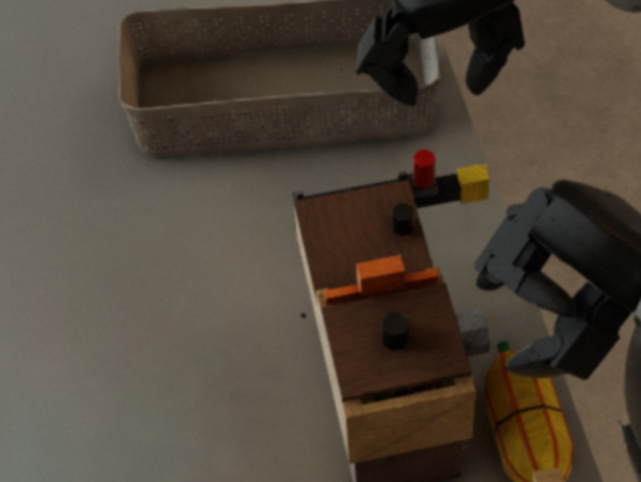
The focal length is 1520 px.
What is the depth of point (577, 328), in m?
0.877
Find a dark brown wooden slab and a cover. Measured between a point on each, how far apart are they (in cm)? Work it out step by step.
Dark brown wooden slab: at (388, 228), depth ≈ 100.7 cm
Cover: at (355, 331), depth ≈ 93.4 cm
Difference in the image plane ≈ 6.5 cm
Depth difference = 100.7 - 93.4 = 7.3 cm
Distance = sqrt(difference in the image plane^2 + depth difference^2) = sqrt(6.5^2 + 7.3^2) = 9.8 cm
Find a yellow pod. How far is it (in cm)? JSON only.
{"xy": [522, 394], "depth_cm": 101.1}
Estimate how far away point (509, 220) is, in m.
0.879
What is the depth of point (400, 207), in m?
0.995
